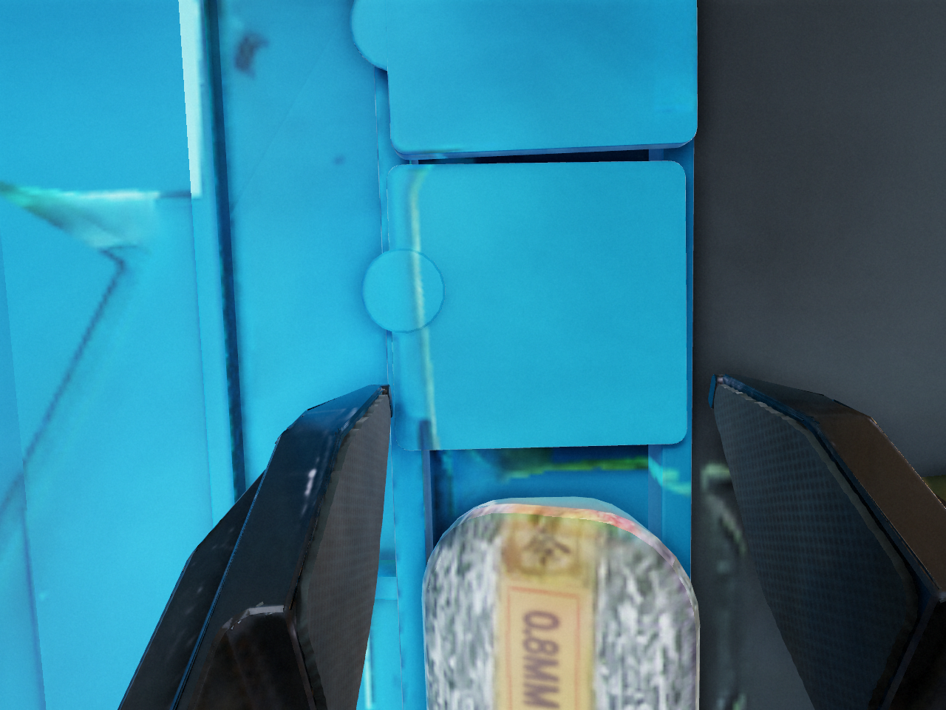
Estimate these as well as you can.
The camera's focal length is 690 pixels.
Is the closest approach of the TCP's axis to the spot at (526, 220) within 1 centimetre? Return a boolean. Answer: False
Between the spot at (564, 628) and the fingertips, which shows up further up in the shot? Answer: The fingertips
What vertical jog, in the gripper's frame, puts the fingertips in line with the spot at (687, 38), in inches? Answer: Up by 1.9 inches
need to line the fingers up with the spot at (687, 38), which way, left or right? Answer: Right
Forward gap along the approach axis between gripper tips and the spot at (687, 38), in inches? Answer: 1.0 inches
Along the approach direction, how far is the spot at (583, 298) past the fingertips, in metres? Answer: 0.010 metres
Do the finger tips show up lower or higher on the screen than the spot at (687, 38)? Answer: Lower
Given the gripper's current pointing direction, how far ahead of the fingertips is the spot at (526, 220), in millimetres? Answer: 15 millimetres
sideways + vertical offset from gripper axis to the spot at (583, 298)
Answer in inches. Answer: Right by 0.2 inches / up by 0.5 inches
